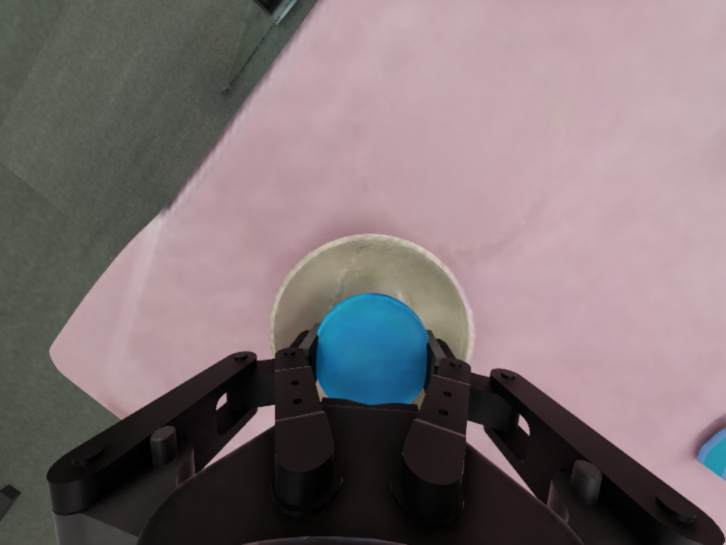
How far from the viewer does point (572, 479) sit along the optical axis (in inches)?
2.40

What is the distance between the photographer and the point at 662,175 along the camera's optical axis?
0.566 ft

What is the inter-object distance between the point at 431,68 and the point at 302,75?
0.088 metres

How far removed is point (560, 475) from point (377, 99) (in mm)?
207

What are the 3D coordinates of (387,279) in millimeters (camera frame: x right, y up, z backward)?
(17, -5, -181)

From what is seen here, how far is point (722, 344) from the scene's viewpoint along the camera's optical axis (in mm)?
189

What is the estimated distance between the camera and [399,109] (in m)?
0.174

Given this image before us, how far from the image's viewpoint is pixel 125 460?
5.8 centimetres

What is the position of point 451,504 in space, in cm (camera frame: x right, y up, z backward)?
(1.7, -4.3, -4.7)

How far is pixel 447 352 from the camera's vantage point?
4.97 inches

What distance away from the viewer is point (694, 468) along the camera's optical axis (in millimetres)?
207

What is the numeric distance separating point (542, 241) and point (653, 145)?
0.092m

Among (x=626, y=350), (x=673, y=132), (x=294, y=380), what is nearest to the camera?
(x=294, y=380)

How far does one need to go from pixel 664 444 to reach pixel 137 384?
1.460 feet

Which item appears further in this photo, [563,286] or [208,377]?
[563,286]

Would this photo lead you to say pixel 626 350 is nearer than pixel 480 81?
No

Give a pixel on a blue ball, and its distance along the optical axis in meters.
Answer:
[373,335], 0.113 meters

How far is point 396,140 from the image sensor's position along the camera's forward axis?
0.583 feet
